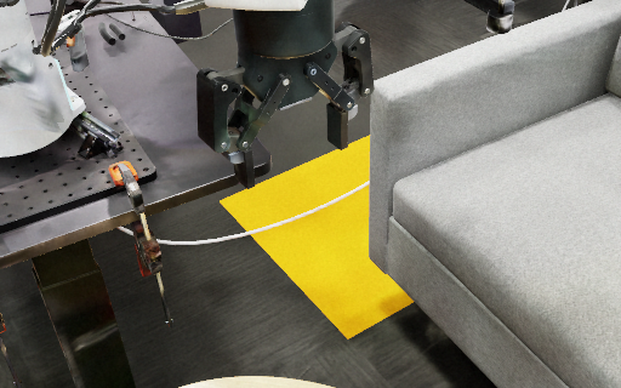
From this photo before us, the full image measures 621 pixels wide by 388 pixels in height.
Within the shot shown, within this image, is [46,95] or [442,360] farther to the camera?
[442,360]

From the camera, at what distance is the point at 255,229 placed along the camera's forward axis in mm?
2071

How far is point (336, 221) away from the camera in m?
2.10

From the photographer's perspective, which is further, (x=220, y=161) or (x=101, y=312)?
(x=101, y=312)

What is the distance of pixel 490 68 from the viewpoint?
1.53 m

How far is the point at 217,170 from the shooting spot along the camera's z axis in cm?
105.2

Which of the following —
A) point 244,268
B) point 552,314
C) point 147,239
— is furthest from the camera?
point 244,268

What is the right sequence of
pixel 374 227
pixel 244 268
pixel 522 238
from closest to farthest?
1. pixel 522 238
2. pixel 374 227
3. pixel 244 268

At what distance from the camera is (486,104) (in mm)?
1589

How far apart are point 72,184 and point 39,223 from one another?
0.07 meters

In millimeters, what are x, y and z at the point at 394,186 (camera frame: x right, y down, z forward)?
(167, -16, 1558)

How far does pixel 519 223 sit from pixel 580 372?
1.004ft

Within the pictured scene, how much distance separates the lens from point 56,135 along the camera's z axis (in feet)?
3.41

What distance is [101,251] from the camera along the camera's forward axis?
80.54 inches

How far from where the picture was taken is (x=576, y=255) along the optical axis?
53.35 inches

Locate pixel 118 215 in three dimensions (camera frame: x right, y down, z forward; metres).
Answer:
(-0.242, 0.027, 0.989)

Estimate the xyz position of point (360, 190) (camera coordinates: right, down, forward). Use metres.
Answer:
(0.141, -0.008, 2.194)

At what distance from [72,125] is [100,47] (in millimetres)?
266

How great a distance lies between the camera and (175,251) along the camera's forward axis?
203.4 cm

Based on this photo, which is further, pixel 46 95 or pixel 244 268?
pixel 244 268

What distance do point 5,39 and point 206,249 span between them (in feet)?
3.76

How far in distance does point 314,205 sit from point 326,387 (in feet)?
3.80

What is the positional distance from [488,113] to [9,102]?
38.22 inches
